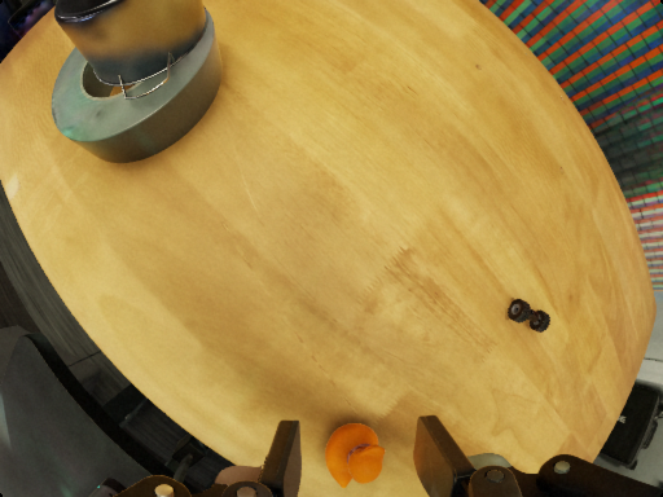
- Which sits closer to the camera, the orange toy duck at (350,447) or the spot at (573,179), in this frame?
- The orange toy duck at (350,447)
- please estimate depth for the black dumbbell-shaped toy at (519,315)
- 20.6 centimetres
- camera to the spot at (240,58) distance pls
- 19.3 centimetres
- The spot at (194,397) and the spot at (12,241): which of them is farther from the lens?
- The spot at (12,241)
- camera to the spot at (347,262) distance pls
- 19.9 centimetres
